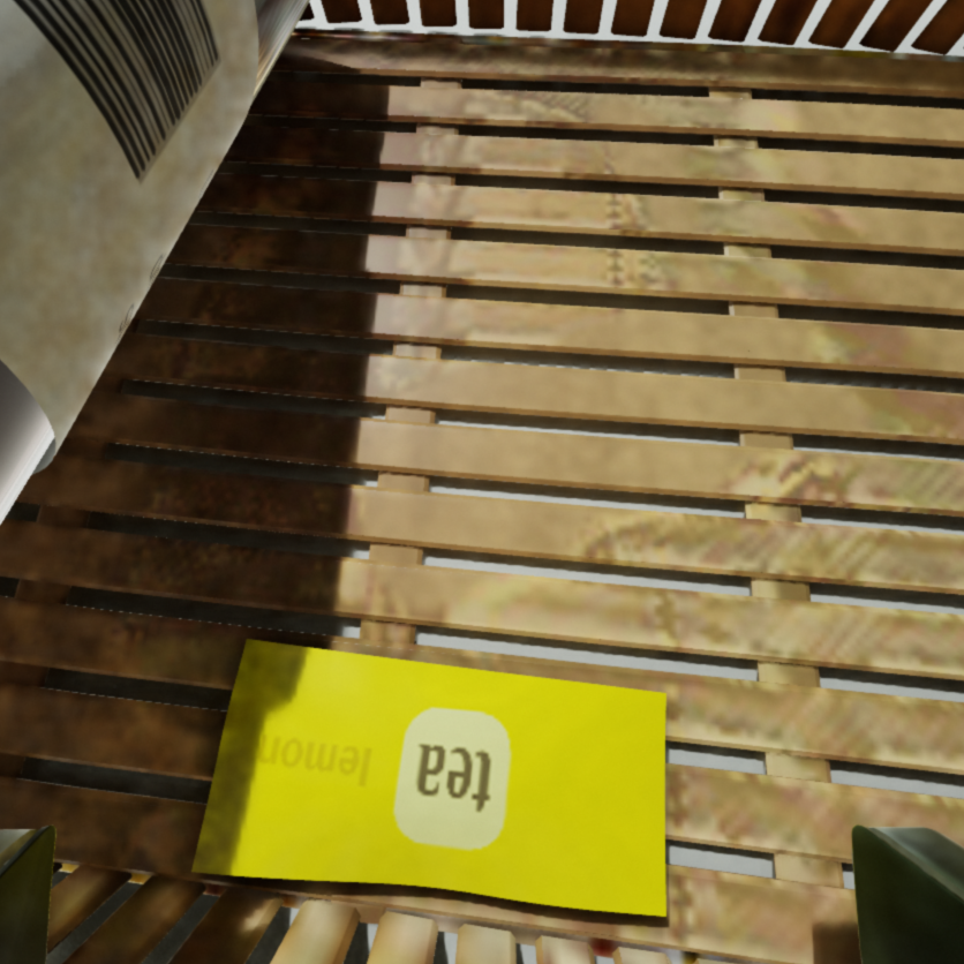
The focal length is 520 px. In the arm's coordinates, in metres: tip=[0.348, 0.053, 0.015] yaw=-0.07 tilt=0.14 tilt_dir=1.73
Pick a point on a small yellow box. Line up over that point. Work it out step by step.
Small yellow box: pixel (594, 808)
Where the gripper would land: (459, 834)
Offset right in the picture ~ 0.019 m
Offset up in the picture ~ 0.002 m
Picture right, in the arm's axes = (cos(yaw), sin(yaw)) = (cos(-0.07), sin(-0.07)) = (0.998, -0.070)
Picture up, in the arm's axes = (-sin(yaw), cos(yaw)) = (0.070, 0.998)
Move = offset right * picture right + offset up * picture up = 0.019 * (0.998, -0.070) + 0.002 * (0.070, 0.998) = (0.019, 0.001) m
Target = tip + move = (0.348, 0.053) + (0.019, 0.001) = (0.367, 0.054) m
Distance to move = sqrt(0.019**2 + 0.001**2) = 0.019 m
Lined up to begin with (within 0.02 m)? 0.019 < 0.02, so yes
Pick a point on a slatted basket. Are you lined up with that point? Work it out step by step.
Slatted basket: pixel (755, 934)
Where the gripper would land: (459, 834)
Offset right in the picture ~ 0.040 m
Offset up in the picture ~ -0.014 m
Picture right, in the arm's axes = (cos(yaw), sin(yaw)) = (cos(-0.07), sin(-0.07)) = (0.998, -0.070)
Picture up, in the arm's axes = (-sin(yaw), cos(yaw)) = (0.070, 0.998)
Move = offset right * picture right + offset up * picture up = 0.040 * (0.998, -0.070) + (-0.014) * (0.070, 0.998) = (0.039, -0.017) m
Target = tip + move = (0.348, 0.053) + (0.039, -0.017) = (0.387, 0.036) m
Distance to move = sqrt(0.039**2 + (-0.017)**2) = 0.043 m
Lined up (within 0.02 m)? 0.043 >= 0.02, so no
